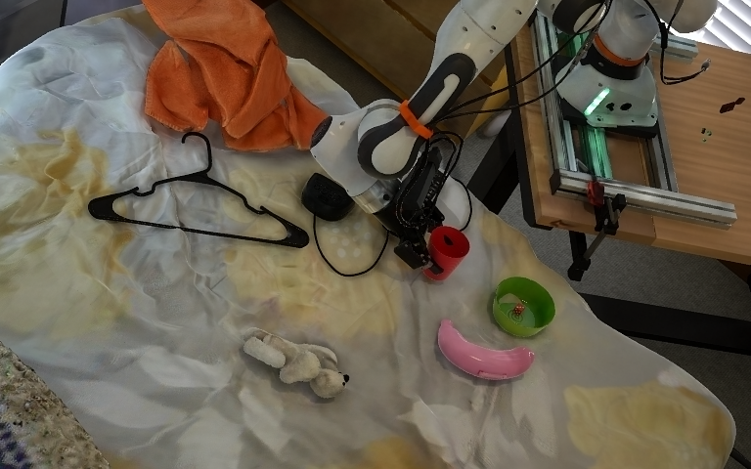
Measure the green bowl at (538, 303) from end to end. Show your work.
Actual span ~ 11.7 cm
Edges: (499, 284), (543, 328)
Apparent span = sqrt((543 - 499)**2 + (328 - 284)**2) = 62 px
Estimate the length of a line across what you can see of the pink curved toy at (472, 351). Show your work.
Actual span ~ 17.1 cm
Edges: (438, 339), (527, 371)
Apparent span = sqrt((527 - 438)**2 + (371 - 339)**2) = 95 px
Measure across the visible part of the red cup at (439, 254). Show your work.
Actual span ~ 10.2 cm
Edges: (425, 274), (458, 230)
Apparent span = sqrt((458 - 425)**2 + (274 - 230)**2) = 55 px
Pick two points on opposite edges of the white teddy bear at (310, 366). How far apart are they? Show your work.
Actual span ~ 19.0 cm
Edges: (244, 340), (348, 382)
Apparent span = sqrt((348 - 244)**2 + (382 - 340)**2) = 112 px
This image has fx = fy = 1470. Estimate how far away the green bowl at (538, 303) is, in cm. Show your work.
Depth = focal length * actual span / apparent span = 1470 * 11.7 / 62 = 277.4 cm
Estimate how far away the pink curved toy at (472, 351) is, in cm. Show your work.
Depth = focal length * actual span / apparent span = 1470 * 17.1 / 95 = 264.6 cm
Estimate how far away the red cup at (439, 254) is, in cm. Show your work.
Depth = focal length * actual span / apparent span = 1470 * 10.2 / 55 = 272.6 cm
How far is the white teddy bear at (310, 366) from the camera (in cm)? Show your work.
Depth = focal length * actual span / apparent span = 1470 * 19.0 / 112 = 249.4 cm
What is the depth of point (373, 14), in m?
3.907
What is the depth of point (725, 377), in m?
3.775
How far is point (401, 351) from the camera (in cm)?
264.6
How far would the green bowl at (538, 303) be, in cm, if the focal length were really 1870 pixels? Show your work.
Depth = focal length * actual span / apparent span = 1870 * 11.7 / 62 = 352.9 cm
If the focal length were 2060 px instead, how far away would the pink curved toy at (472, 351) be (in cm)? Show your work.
Depth = focal length * actual span / apparent span = 2060 * 17.1 / 95 = 370.8 cm
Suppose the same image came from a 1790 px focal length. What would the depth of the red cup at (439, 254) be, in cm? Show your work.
Depth = focal length * actual span / apparent span = 1790 * 10.2 / 55 = 332.0 cm
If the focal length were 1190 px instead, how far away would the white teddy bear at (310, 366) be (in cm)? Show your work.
Depth = focal length * actual span / apparent span = 1190 * 19.0 / 112 = 201.9 cm
